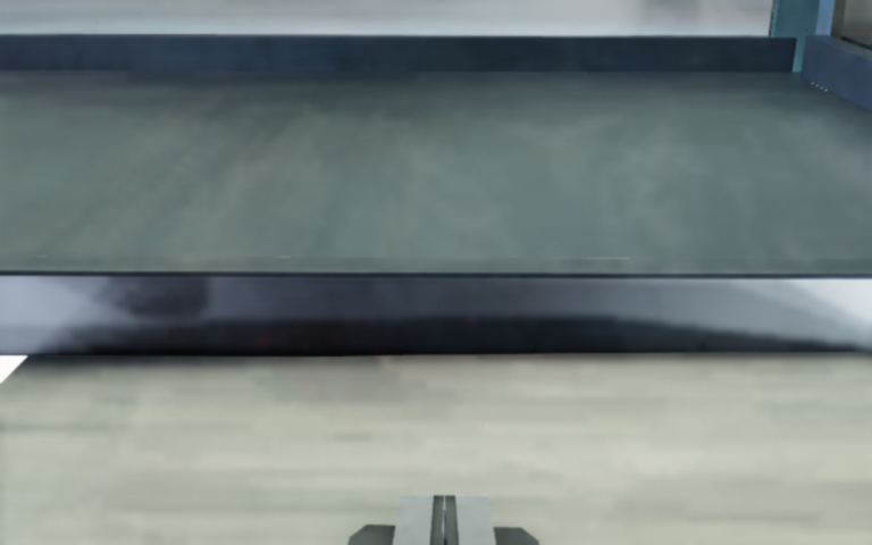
- quick check: the spot at pixel (200, 383) left or right of the tool tip
- left
- For this image, determine the depth of the spot at pixel (200, 383). (in cm) Roughly is fine. Don't use digits.
- twenty-three centimetres
- i need the depth for the spot at pixel (738, 142)
(in cm) Roughly is fine. Don't use digits.
- forty centimetres
